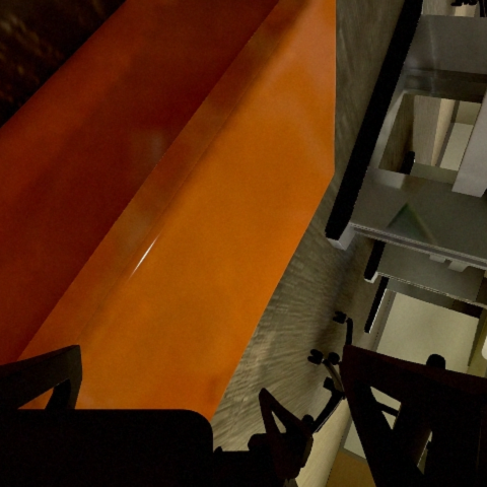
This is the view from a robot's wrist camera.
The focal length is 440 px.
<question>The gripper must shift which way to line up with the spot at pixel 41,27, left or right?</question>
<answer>From what I can see, left.</answer>
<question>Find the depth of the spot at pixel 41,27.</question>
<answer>I'd say 33.8 centimetres.</answer>
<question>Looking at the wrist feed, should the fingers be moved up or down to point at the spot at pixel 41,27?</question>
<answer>Up, in its own frame.</answer>
